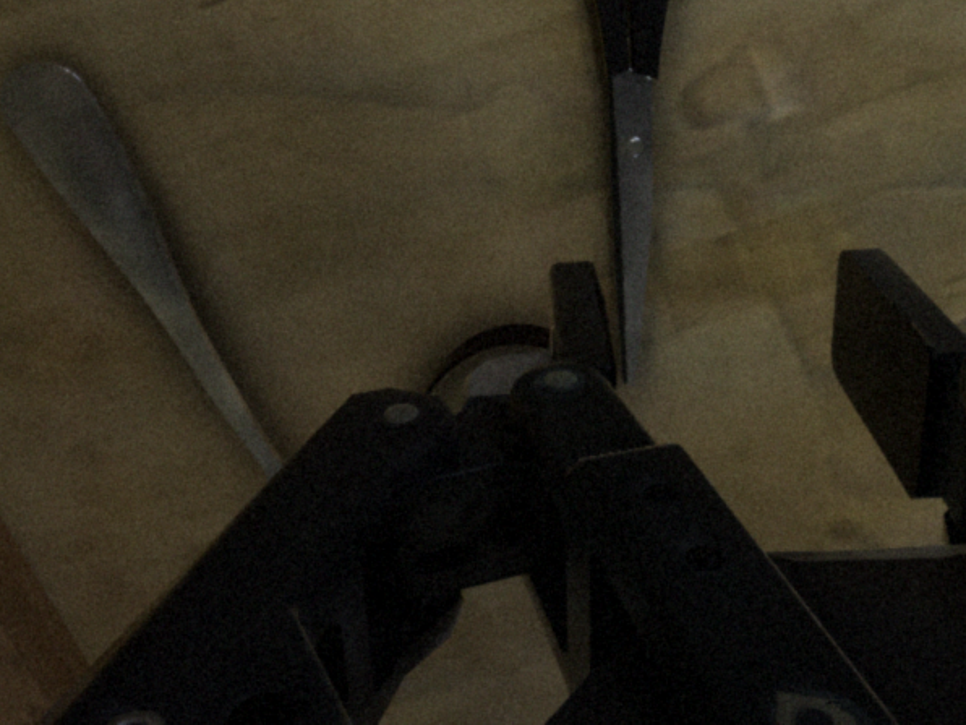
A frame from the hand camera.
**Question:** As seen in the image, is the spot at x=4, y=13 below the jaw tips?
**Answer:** no

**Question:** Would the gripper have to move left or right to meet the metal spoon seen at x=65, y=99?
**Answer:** left

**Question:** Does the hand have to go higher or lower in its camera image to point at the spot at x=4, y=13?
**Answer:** up

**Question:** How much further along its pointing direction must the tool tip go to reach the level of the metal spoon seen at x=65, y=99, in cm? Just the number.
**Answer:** 10.6

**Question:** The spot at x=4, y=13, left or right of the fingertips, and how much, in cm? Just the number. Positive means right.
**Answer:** -15.6

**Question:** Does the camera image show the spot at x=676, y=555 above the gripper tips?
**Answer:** no

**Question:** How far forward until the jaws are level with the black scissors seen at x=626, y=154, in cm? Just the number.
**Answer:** 10.3

